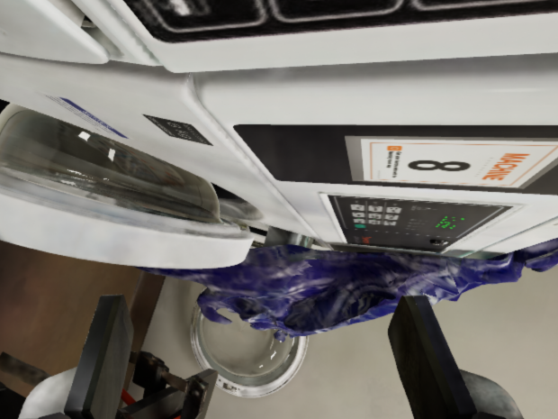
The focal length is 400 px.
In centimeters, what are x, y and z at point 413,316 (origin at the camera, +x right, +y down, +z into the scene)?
(3.8, 3.2, 11.9)

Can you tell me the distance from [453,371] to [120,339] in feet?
0.30

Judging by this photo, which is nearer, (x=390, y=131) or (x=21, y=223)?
(x=390, y=131)

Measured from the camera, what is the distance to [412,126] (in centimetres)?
19.0

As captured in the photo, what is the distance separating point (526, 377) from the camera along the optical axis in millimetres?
1424

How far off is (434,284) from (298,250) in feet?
0.69

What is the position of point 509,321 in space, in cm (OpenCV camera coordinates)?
(79.4, 39.8, 147.2)

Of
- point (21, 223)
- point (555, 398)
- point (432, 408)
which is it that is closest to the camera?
point (432, 408)

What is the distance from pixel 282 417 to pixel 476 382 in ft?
5.36

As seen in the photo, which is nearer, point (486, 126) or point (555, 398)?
point (486, 126)

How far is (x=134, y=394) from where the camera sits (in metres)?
1.68

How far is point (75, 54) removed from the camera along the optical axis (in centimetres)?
15.4

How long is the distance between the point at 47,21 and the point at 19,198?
0.26m

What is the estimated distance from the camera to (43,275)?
48.41 inches

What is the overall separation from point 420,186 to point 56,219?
0.30m

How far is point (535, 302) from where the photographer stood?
1.47 metres

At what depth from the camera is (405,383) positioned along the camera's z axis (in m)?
0.12

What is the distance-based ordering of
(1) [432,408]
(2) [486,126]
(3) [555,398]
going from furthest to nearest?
1. (3) [555,398]
2. (2) [486,126]
3. (1) [432,408]

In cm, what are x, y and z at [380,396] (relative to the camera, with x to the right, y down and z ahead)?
(36.6, 70.3, 149.2)

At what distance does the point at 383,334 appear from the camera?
5.049ft

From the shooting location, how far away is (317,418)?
1.51m

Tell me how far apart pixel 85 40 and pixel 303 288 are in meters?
0.56

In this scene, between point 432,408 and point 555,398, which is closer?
point 432,408
